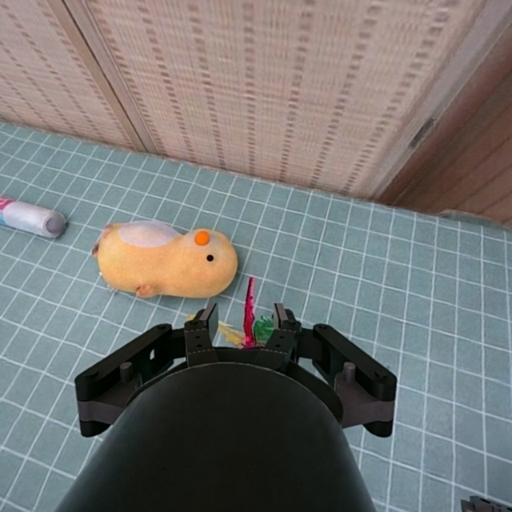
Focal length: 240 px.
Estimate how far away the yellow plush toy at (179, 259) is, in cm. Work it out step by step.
Real size ≈ 19.2 cm
Opposite edges: (97, 259), (236, 259)
Size in the image = 236 - 97 = 139 px
Depth = focal length · real size / size in the image = 240 · 19.2 / 139 = 33.2 cm
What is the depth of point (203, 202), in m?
0.460
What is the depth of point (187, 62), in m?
0.326
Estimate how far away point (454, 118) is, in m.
0.301
